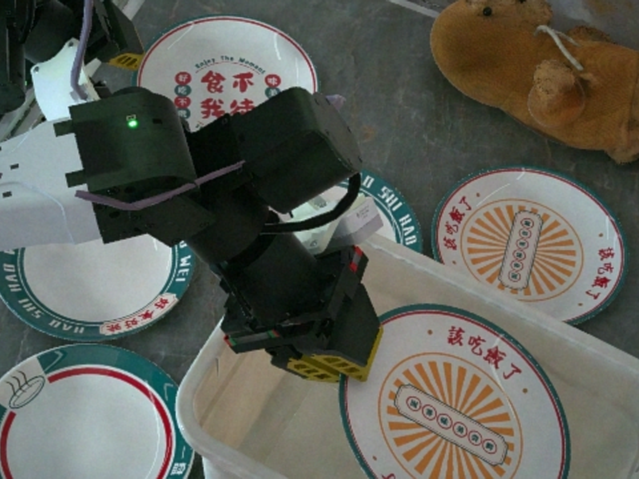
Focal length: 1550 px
How far away does pixel (481, 422) sit from the point where this was shot? I need it in metres. -> 1.11
The brown plush toy at pixel (630, 91) or pixel (325, 104): which one is farther away from the camera? -> brown plush toy at pixel (630, 91)
Pixel (394, 125) — depth? I need it in metres. -> 1.51
How far does the camera sit from pixel (498, 333)? I need it in metres. -> 1.14
Please report the distance between the lens and pixel (541, 166). I need it in metres. -> 1.47
Given pixel (105, 12) and pixel (25, 182), return the one closer to the camera. -> pixel (25, 182)
Please give distance of pixel (105, 12) from the brown plush toy at pixel (630, 91). I need it in metres. -> 0.49
